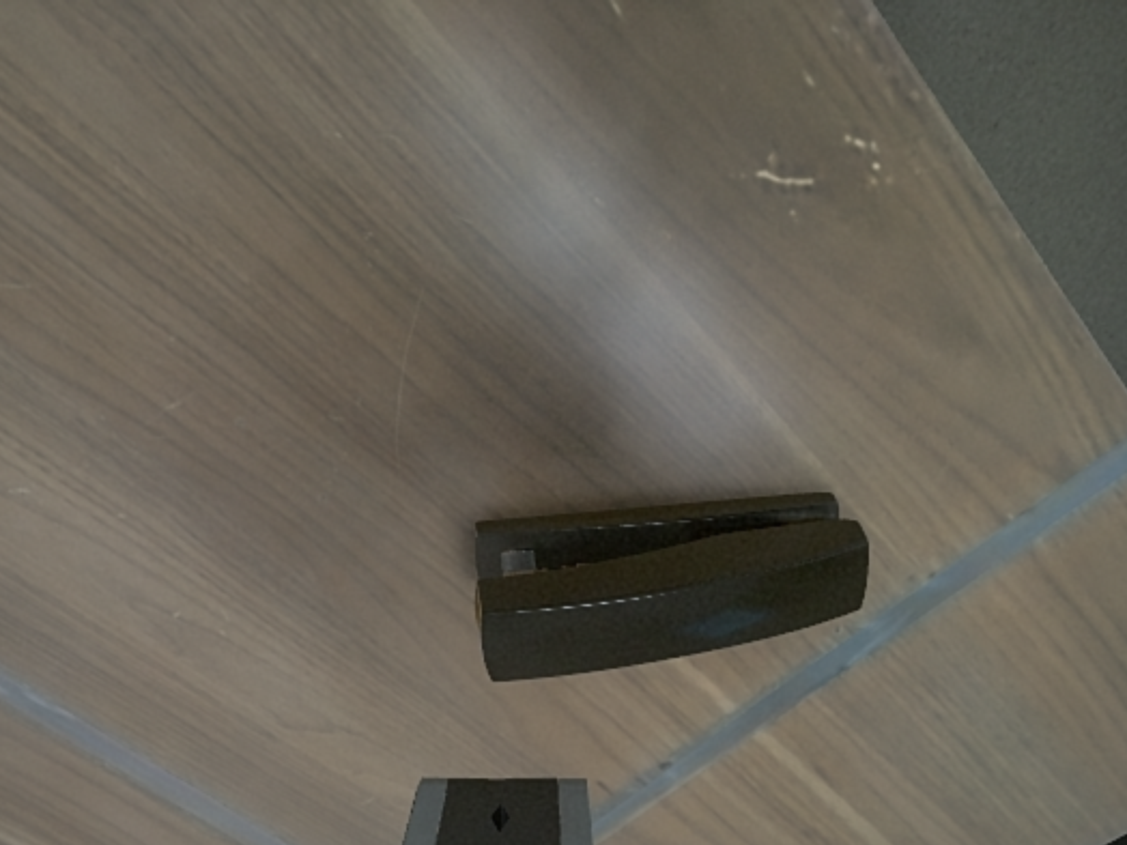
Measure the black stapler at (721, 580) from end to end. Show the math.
Real span ≈ 14.3 cm
Opposite edges: (475, 602), (868, 568)
Span in the image = √((868 − 475)² + (602 − 568)²) = 394 px
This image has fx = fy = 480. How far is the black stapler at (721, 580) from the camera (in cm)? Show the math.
Depth = focal length × real span ÷ span in the image = 480 × 14.3 ÷ 394 = 17.4 cm
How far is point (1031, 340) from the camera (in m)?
0.193
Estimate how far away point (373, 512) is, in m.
0.214
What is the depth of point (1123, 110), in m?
0.933
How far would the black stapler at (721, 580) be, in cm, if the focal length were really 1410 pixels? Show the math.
Depth = focal length × real span ÷ span in the image = 1410 × 14.3 ÷ 394 = 51.2 cm
